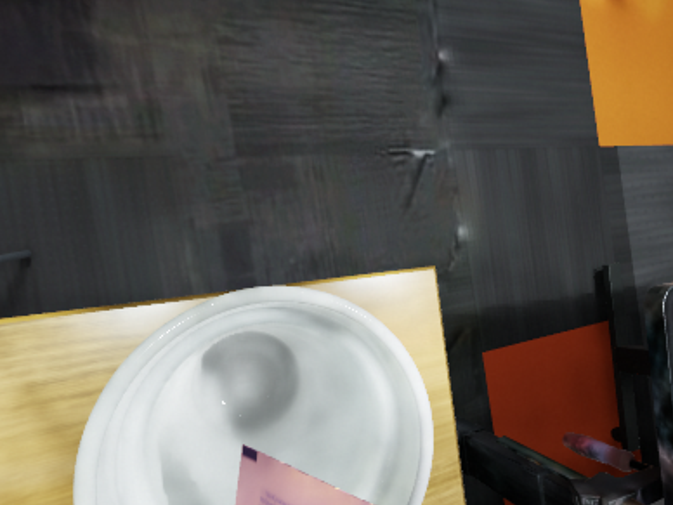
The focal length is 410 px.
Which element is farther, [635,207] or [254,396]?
[635,207]

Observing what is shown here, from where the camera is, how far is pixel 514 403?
3.828 ft

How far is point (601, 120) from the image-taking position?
1398 millimetres

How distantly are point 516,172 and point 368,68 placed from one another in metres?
0.545

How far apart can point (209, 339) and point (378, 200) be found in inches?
40.83

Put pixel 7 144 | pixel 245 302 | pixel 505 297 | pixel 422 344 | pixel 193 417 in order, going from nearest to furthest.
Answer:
pixel 245 302, pixel 193 417, pixel 422 344, pixel 7 144, pixel 505 297

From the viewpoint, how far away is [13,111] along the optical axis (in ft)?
3.109

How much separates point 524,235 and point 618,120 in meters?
0.620

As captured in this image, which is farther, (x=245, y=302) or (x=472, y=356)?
(x=472, y=356)

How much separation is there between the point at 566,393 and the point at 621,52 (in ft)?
4.094

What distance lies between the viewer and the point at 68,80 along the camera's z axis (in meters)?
0.982

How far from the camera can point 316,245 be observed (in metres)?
1.072

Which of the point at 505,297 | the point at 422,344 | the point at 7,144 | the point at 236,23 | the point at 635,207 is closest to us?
the point at 422,344

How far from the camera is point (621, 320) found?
122.7 centimetres

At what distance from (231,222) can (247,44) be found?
440 mm

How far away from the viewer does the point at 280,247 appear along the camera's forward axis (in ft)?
3.436

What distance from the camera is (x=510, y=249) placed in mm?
1232

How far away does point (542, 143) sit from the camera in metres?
1.314

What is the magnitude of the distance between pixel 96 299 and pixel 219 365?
83.1 centimetres

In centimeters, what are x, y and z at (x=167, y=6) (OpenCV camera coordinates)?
(-36.8, -54.6, 105.6)

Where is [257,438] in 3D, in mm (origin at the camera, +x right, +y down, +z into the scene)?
(-39, 96, 207)

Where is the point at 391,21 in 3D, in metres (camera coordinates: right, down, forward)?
(0.166, -0.633, 1.212)

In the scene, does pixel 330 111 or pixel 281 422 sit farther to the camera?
pixel 330 111
